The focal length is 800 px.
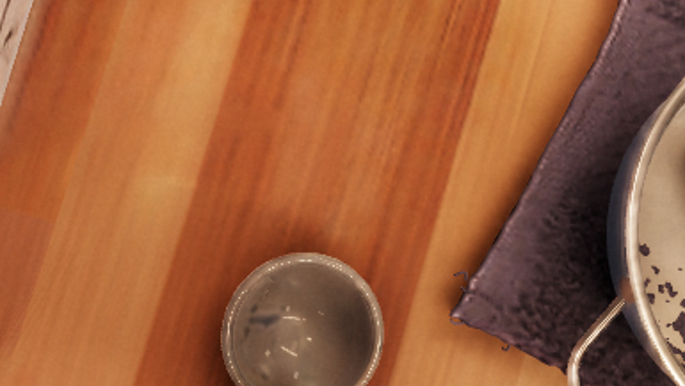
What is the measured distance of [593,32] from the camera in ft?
0.638

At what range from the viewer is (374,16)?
0.194m

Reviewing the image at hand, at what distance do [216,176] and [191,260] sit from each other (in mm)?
21

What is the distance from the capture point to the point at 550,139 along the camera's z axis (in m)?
0.186

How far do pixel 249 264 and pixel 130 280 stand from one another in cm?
2.8

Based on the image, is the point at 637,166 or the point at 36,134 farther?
the point at 36,134

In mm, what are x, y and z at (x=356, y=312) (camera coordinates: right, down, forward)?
(3, 27, 183)

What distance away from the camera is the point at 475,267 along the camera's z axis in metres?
0.193

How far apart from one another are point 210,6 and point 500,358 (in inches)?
4.34

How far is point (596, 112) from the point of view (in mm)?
185

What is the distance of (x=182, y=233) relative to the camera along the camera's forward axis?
0.630ft

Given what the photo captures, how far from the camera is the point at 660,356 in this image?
0.510ft

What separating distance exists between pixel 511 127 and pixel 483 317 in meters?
0.047

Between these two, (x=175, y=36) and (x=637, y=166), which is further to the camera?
(x=175, y=36)

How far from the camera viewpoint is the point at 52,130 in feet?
0.631

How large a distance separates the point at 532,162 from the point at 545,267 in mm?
26

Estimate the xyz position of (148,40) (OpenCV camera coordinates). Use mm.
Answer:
(-46, -37, 193)

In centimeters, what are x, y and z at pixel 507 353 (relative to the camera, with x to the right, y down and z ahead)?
(4.0, 3.9, 19.2)

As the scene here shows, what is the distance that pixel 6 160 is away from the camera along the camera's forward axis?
19.2cm

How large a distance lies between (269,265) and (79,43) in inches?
2.85
